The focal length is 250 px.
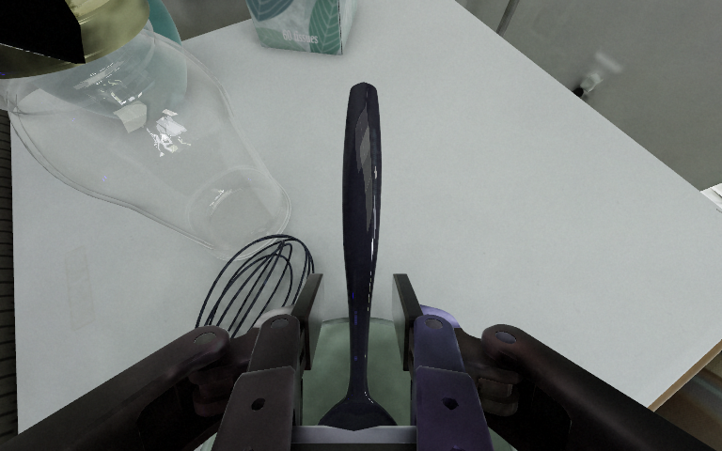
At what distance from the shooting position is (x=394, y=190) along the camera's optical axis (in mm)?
249

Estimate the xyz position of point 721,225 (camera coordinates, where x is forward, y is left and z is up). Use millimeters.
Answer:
(230, -339, 0)

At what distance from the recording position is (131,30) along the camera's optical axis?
0.271 feet

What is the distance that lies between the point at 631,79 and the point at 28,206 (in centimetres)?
99.5

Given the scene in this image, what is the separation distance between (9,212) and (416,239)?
513 mm

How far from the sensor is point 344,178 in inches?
4.33

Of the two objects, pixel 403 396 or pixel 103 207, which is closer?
pixel 403 396

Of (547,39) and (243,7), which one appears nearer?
(243,7)

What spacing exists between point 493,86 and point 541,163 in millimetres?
118

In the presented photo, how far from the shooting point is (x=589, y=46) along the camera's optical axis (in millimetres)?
557

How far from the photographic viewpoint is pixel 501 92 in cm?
29.9

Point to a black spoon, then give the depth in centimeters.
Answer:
[365, 240], 11.2 centimeters

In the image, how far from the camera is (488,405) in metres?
0.069

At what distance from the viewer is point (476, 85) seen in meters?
0.304

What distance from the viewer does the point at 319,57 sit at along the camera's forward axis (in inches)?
12.87

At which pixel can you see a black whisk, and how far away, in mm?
(220, 320), 158 mm

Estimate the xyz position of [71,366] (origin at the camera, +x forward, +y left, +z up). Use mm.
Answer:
(191, 226, -110)

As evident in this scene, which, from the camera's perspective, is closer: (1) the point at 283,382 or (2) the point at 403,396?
(1) the point at 283,382

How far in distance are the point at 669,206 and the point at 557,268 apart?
14.1cm
